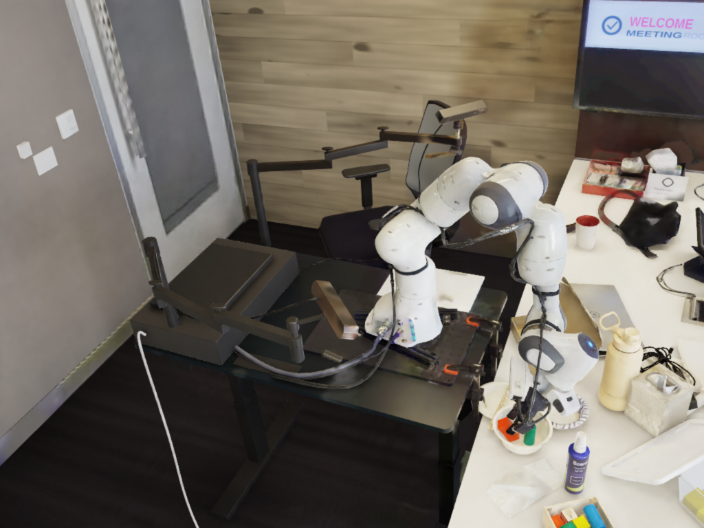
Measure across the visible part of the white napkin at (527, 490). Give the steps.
Physical size ≈ 8.8 cm
Endpoints: (517, 473), (535, 501)
Size in pixels = √((535 - 517)² + (501 - 473)²) = 33 px
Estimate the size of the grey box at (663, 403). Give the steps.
Physical size ≈ 18.7 cm
Endpoints: (630, 381), (685, 418)
Size in pixels = √((685 - 630)² + (418 - 381)²) = 66 px
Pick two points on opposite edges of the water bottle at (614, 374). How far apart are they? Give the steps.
Physical size ≈ 7.6 cm
Endpoints: (603, 372), (631, 379)
Size in pixels = √((631 - 603)² + (379 - 372)²) = 29 px
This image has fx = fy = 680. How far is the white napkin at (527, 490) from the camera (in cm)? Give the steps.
Distance = focal length · physical size / size in pixels = 680 · 8.8 / 33 = 181.3 cm
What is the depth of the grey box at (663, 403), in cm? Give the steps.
Distance = focal length · physical size / size in pixels = 680 · 18.7 / 66 = 192.7 cm
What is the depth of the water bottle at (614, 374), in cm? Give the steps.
Distance = focal length · physical size / size in pixels = 680 · 7.6 / 29 = 178.2 cm
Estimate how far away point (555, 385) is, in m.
1.661
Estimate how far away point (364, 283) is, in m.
2.249
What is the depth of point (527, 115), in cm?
337.7
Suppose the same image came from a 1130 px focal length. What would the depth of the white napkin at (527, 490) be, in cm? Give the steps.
Distance = focal length · physical size / size in pixels = 1130 · 8.8 / 33 = 301.3 cm
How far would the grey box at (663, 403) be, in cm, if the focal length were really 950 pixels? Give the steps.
Distance = focal length · physical size / size in pixels = 950 · 18.7 / 66 = 269.2 cm
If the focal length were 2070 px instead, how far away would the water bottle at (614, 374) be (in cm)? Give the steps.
Distance = focal length · physical size / size in pixels = 2070 · 7.6 / 29 = 542.5 cm
